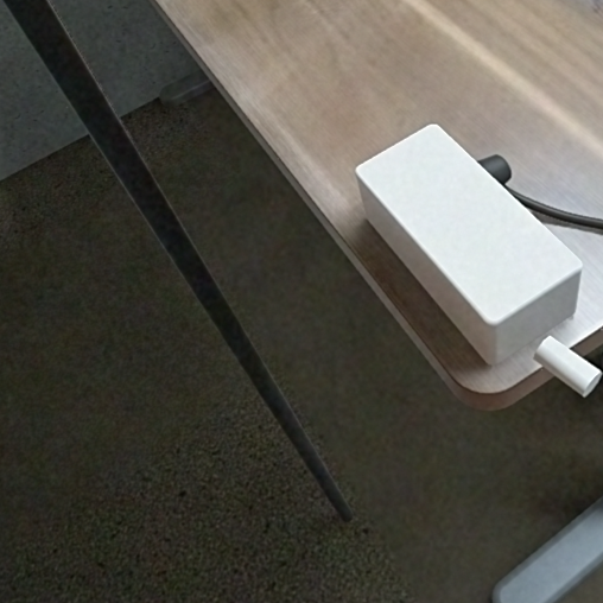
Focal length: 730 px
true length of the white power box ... 14 cm.
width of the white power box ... 8 cm.
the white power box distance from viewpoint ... 43 cm.
